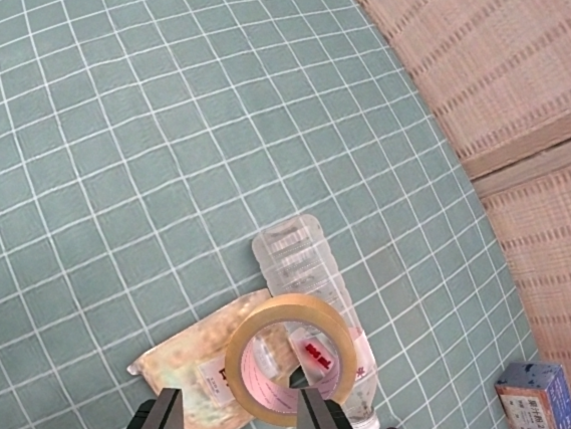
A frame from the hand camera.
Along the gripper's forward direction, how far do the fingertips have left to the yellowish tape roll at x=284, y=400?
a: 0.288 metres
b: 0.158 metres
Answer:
b
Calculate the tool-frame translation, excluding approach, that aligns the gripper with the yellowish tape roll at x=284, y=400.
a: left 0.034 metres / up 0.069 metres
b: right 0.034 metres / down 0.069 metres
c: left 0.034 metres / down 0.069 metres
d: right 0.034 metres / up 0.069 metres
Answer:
b
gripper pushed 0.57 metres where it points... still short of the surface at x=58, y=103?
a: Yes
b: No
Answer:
b
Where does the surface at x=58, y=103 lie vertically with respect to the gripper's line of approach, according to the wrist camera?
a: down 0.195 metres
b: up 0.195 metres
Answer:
b
